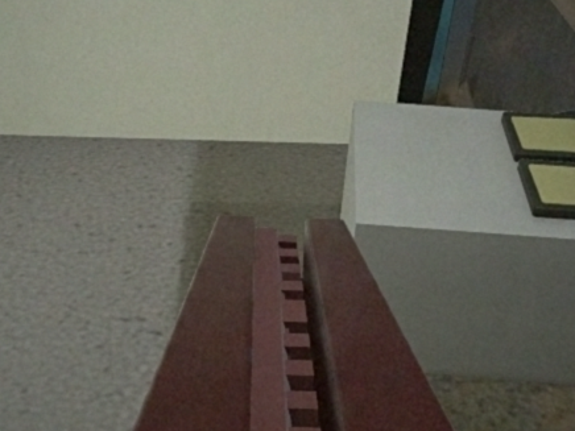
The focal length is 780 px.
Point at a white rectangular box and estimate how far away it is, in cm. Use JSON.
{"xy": [532, 219], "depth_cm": 119.3}
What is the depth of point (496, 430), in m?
1.264
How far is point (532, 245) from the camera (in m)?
1.171
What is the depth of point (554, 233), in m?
1.166
